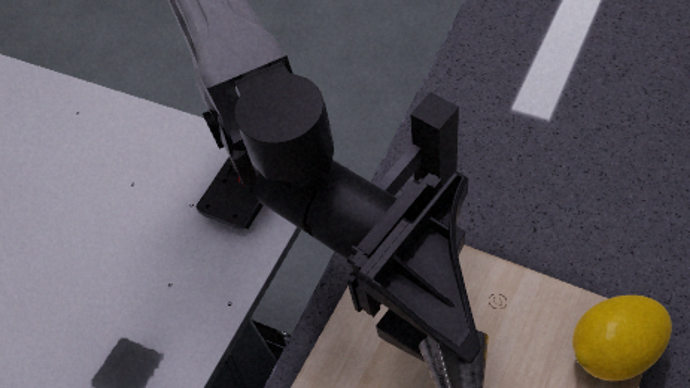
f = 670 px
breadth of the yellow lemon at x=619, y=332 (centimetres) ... 8.0
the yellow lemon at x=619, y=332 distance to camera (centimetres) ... 53.2
